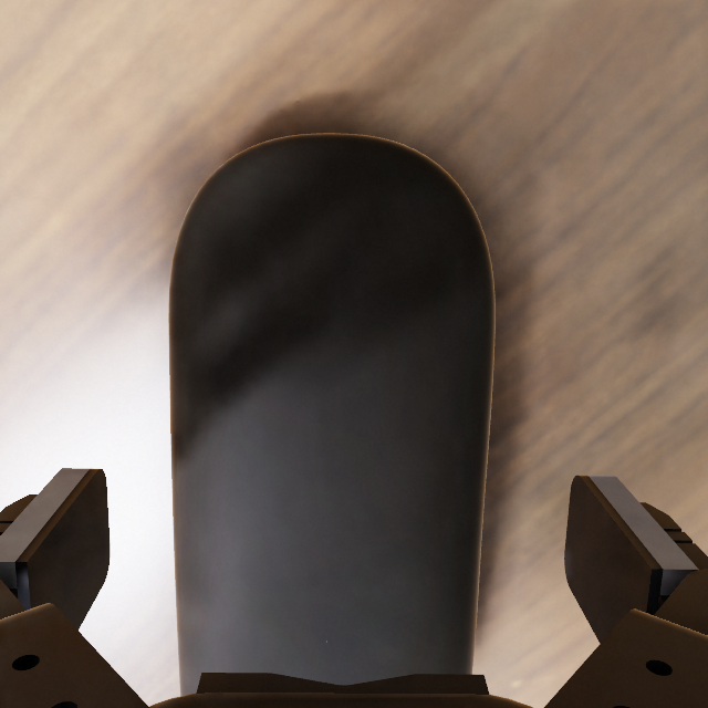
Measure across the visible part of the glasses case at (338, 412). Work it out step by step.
Actual span: about 6.6 cm
Endpoints: (170, 415), (491, 410)
Span in the image = sqrt((491 - 170)^2 + (415 - 410)^2) = 321 px
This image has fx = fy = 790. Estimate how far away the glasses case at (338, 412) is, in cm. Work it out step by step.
Depth = focal length * actual span / span in the image = 790 * 6.6 / 321 = 16.2 cm
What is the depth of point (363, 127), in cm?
18.0
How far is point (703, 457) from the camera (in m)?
0.20
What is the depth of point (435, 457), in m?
0.16
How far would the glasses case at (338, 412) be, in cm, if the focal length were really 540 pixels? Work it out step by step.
Depth = focal length * actual span / span in the image = 540 * 6.6 / 321 = 11.1 cm
